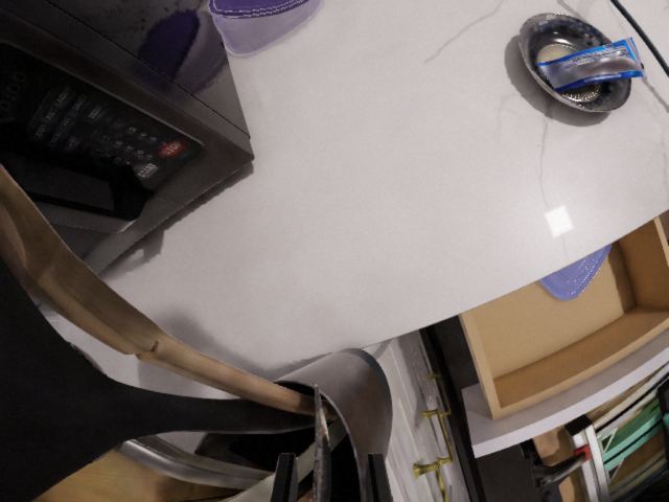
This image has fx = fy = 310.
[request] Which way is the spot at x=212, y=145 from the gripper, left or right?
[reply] Left for the spot at x=212, y=145.
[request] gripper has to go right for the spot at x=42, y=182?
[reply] no
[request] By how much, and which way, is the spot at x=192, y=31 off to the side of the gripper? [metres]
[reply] Close to 0.160 metres left.
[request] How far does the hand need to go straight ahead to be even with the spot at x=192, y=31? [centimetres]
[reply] It's 21.9 centimetres.
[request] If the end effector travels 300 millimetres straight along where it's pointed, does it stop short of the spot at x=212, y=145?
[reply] no
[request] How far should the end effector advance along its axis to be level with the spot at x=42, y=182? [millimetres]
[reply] Around 101 millimetres to go.
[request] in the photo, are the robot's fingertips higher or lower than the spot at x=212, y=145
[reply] The robot's fingertips are lower in the photo.
